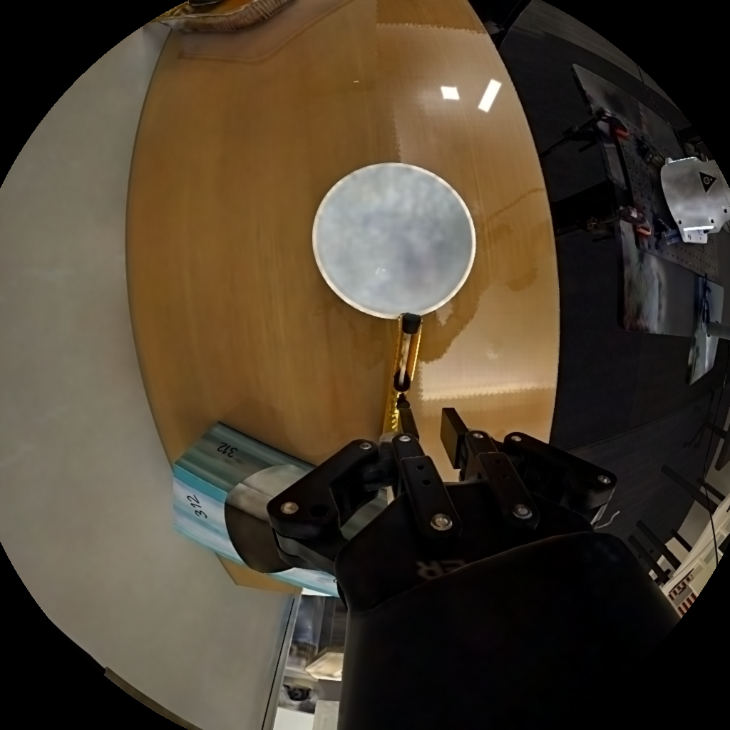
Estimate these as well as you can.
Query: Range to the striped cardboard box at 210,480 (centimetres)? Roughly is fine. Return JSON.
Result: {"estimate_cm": 22}
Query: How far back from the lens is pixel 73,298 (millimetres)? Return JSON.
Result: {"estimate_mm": 190}
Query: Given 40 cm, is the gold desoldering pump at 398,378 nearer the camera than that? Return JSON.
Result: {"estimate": true}
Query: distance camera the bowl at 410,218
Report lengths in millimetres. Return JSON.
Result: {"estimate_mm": 236}
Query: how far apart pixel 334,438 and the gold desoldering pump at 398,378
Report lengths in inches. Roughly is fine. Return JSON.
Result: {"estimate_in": 4}
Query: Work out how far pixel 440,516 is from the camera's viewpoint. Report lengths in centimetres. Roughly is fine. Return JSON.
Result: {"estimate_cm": 7}
